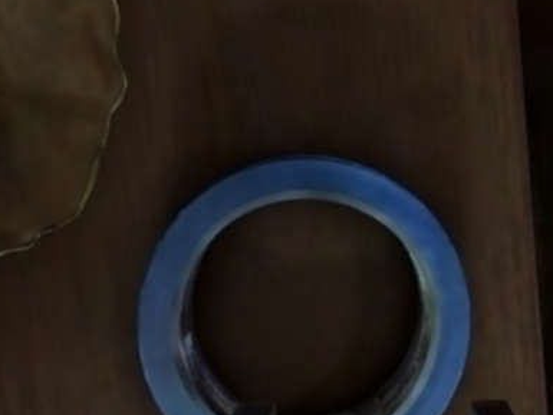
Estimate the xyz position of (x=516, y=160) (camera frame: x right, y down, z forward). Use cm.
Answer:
(7.6, -1.5, 23.0)

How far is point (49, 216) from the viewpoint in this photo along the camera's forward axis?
18.9 centimetres

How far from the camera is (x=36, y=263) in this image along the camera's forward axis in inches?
9.40

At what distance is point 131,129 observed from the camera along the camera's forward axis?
0.234m

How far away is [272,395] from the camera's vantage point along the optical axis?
23.9cm

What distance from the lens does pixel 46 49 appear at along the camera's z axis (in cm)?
19.3

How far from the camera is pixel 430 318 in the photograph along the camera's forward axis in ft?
0.692

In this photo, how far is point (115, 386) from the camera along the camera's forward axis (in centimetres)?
24.1

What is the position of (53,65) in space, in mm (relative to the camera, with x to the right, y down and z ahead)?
(-54, -35, 192)

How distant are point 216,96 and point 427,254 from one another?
8.1 centimetres

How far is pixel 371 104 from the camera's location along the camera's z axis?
0.756 ft

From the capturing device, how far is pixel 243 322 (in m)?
0.237

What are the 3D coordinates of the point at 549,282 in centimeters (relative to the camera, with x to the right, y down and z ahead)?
(24.1, 6.6, 63.5)
